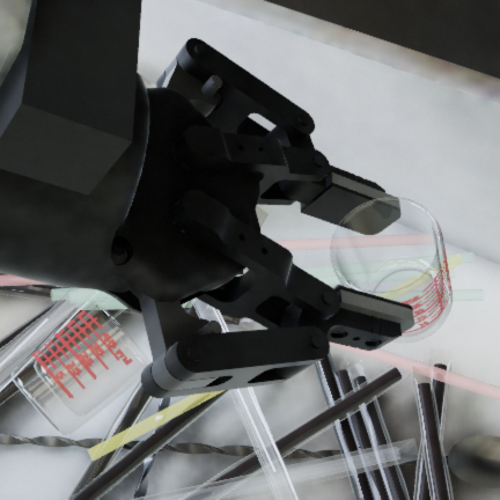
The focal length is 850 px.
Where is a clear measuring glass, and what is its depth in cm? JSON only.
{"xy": [85, 372], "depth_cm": 39.0}
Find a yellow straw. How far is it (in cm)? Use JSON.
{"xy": [123, 440], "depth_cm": 38.7}
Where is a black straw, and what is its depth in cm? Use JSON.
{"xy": [317, 425], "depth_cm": 39.3}
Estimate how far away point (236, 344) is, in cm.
26.7
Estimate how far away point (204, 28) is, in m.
0.42
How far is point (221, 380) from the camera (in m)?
0.28
